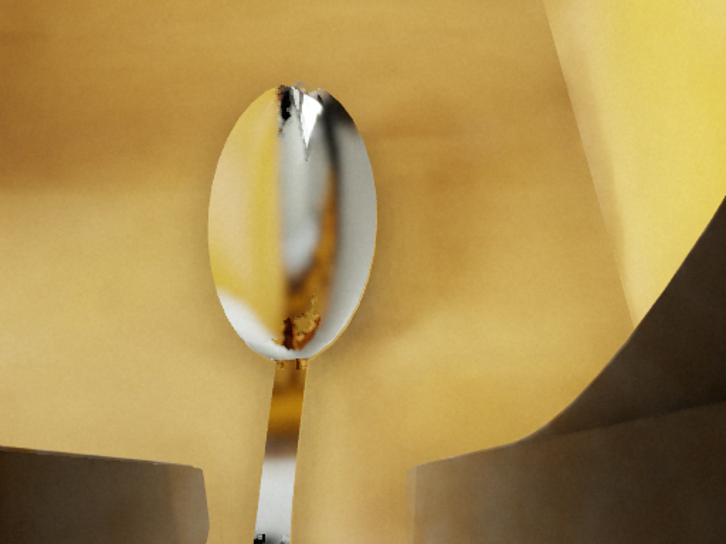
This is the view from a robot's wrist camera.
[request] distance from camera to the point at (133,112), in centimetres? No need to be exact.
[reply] 18
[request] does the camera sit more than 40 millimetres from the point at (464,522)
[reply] yes
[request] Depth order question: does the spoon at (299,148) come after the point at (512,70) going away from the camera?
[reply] no
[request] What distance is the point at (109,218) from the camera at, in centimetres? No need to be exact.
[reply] 16
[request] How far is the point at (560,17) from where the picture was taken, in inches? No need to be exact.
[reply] 7
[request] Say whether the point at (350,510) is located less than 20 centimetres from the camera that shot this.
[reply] yes
